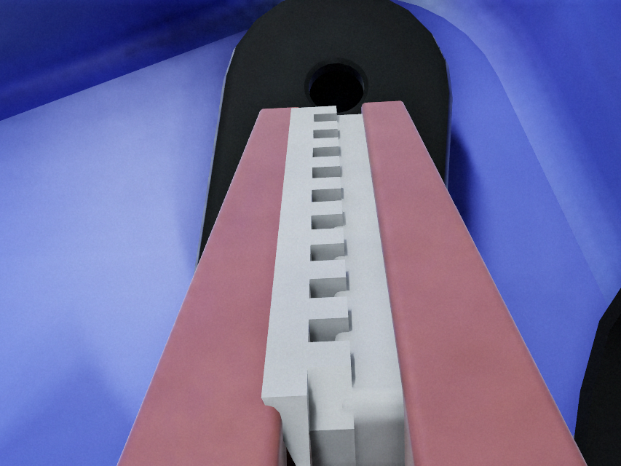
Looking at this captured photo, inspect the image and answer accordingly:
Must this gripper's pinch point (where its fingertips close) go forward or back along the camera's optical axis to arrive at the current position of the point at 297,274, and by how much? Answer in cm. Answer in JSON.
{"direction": "back", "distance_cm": 3.2}

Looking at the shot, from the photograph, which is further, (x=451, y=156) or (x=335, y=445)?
(x=451, y=156)

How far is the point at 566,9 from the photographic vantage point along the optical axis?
0.315 feet

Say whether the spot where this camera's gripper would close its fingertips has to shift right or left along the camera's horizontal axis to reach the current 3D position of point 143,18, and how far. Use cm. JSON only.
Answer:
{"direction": "left", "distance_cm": 2.5}

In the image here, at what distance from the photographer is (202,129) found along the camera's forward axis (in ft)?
0.35

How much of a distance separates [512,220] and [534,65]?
0.02 m

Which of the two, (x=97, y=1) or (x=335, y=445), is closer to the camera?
(x=335, y=445)

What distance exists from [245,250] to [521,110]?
0.07 meters

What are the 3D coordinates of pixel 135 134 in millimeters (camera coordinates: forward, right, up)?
(108, -24, 13)

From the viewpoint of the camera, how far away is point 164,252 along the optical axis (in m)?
0.10

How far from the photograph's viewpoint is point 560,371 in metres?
0.10

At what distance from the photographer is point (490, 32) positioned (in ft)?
0.36

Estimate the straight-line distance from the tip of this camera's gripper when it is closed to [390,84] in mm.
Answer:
21

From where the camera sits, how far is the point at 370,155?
0.199ft

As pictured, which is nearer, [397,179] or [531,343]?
[397,179]

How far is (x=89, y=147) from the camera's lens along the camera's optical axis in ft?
0.35

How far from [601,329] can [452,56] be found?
4.9 cm

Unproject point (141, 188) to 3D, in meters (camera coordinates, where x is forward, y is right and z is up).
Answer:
(0.106, -0.023, 0.006)

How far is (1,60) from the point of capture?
0.347ft

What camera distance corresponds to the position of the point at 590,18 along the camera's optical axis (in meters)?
0.09

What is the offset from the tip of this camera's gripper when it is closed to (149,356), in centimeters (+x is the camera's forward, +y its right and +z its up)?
(2.6, -2.3, -1.9)

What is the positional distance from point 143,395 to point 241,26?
0.05m

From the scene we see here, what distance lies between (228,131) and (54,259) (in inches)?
1.29

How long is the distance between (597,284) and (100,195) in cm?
6.6

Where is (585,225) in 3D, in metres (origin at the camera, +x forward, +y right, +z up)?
(0.102, 0.036, 0.001)
